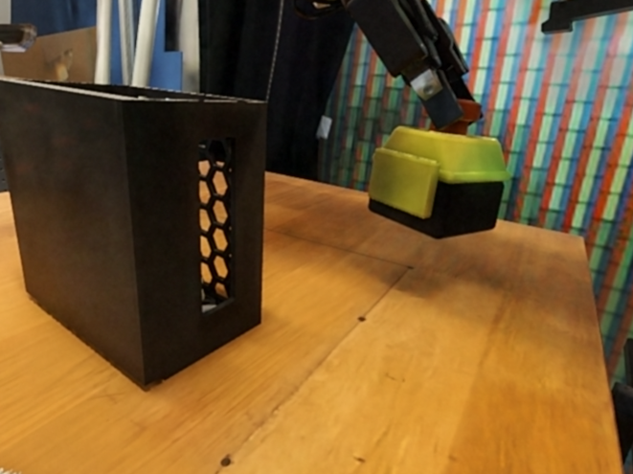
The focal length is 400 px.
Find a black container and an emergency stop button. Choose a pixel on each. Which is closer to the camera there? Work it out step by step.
Black container: pixel (63, 170), depth ≈ 19.2 cm
Emergency stop button: pixel (430, 191), depth ≈ 27.3 cm
Compare the depths: 19.2 < 27.3
Answer: black container
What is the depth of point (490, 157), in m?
0.296
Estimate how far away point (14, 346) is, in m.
0.218
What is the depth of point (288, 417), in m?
0.186
